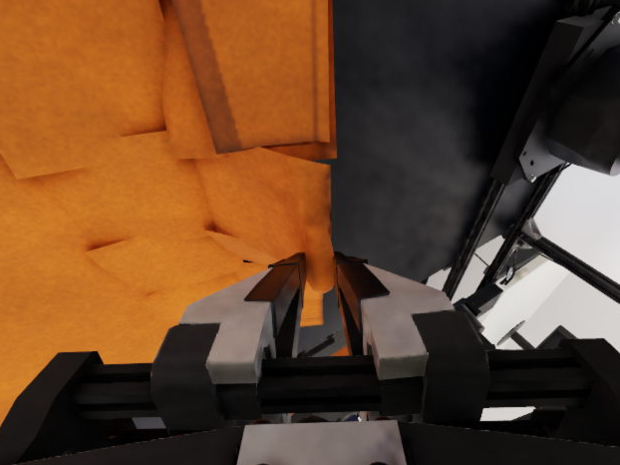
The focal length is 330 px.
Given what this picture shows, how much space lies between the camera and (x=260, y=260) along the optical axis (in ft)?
0.912

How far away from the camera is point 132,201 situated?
0.662 ft

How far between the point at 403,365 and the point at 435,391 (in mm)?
11

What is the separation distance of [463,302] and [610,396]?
0.726 metres

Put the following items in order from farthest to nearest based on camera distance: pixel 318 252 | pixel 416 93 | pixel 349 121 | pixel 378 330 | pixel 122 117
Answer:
pixel 416 93, pixel 349 121, pixel 122 117, pixel 318 252, pixel 378 330

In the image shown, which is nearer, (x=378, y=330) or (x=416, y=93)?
(x=378, y=330)

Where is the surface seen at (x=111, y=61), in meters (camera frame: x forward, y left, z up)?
(0.157, 0.094, 0.081)

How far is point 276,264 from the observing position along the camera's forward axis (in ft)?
0.462

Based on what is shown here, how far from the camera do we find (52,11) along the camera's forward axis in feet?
0.467

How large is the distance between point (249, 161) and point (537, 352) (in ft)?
0.455

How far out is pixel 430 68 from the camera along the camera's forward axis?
0.291 m

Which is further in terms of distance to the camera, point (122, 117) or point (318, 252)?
point (122, 117)

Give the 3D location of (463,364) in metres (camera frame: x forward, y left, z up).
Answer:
(0.075, -0.035, -0.030)

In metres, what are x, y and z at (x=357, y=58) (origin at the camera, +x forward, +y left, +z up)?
(0.247, -0.036, 0.131)

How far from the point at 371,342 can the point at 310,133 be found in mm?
100

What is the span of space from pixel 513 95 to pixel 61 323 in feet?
1.656

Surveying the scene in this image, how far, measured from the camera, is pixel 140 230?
0.219 metres

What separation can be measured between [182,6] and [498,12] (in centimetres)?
28.4

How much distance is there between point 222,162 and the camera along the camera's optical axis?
0.177 metres

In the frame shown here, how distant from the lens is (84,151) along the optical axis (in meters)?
0.173

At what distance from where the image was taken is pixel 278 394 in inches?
3.23

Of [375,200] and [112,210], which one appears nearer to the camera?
[112,210]

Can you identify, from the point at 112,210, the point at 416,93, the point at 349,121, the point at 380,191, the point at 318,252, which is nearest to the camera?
the point at 318,252
